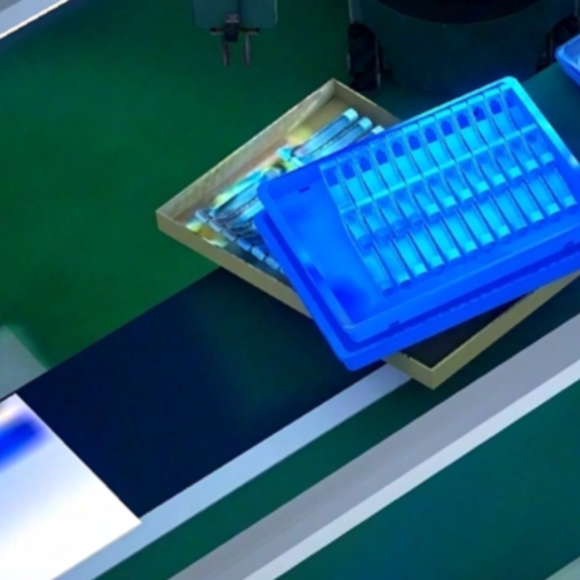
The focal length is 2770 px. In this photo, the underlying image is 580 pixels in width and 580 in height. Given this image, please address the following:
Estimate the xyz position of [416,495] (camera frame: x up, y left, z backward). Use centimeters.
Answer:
(-30.9, -19.0, -416.3)

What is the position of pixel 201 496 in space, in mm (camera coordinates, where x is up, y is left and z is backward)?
(-312, 134, -4185)

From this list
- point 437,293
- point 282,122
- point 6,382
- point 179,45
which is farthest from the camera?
point 179,45

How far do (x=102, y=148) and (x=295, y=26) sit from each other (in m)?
0.501

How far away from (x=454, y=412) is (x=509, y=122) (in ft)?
4.404

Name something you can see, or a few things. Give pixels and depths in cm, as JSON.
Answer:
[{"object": "tray", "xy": [303, 208], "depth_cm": 429.3}]

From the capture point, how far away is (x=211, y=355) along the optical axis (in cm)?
434.0

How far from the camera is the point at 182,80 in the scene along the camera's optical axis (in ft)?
18.879

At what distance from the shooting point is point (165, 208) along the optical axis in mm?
4387

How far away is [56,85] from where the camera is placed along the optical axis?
577.1 cm

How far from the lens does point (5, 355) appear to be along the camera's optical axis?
17.611 feet

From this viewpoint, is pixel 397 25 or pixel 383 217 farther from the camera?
pixel 397 25

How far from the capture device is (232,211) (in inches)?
173.99

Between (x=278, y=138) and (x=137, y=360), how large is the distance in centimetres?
44.7

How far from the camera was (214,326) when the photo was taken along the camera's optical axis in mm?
4373

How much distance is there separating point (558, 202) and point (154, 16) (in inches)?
71.10

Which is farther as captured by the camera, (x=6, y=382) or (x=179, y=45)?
(x=179, y=45)

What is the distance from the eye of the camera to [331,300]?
412.8cm
